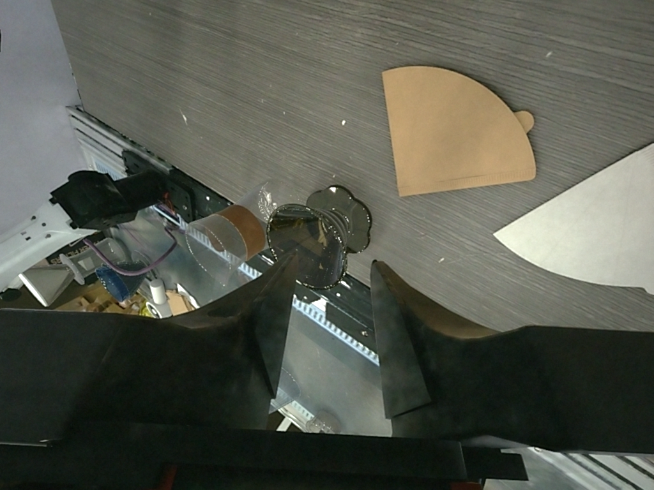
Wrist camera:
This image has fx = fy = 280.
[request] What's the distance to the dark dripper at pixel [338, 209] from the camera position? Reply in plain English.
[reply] It's 341 mm away.
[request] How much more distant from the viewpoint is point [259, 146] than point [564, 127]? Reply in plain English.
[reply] It's 168 mm farther away.
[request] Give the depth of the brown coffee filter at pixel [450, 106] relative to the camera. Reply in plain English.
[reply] Depth: 240 mm.
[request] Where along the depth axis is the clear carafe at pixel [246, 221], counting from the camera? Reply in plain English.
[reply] Maybe 325 mm.
